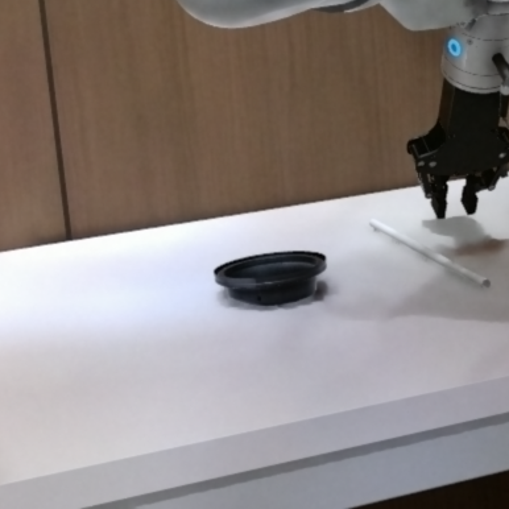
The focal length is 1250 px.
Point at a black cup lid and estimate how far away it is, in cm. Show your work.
Position in the image: (241, 285)
Endpoints: (217, 284), (317, 274)
Size in the image = sqrt((317 - 217)^2 + (284 - 274)^2) = 100 px
Real size: about 7.8 cm
Depth = focal length * real size / size in the image = 1250 * 7.8 / 100 = 97.5 cm
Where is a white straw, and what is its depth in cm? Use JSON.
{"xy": [397, 238], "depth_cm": 109.9}
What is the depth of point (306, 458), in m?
0.758
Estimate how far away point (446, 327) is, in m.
0.878
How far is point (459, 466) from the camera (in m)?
0.795
